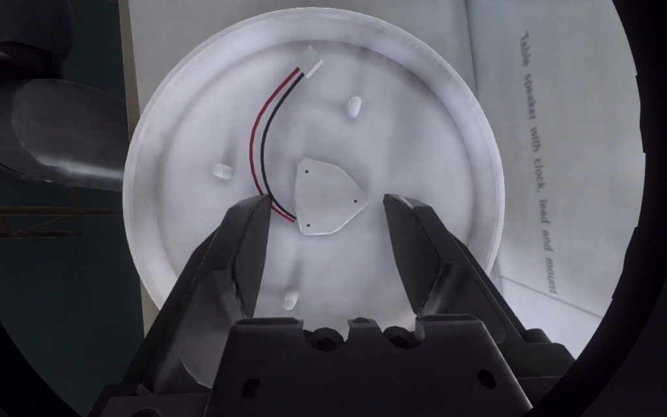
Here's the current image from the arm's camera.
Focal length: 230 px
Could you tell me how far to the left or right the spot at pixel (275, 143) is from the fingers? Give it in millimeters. left by 26 millimeters
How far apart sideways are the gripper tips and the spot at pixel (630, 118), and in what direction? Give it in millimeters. right by 132 millimeters
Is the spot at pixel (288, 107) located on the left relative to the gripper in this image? yep
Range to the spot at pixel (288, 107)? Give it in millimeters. 115 millimeters
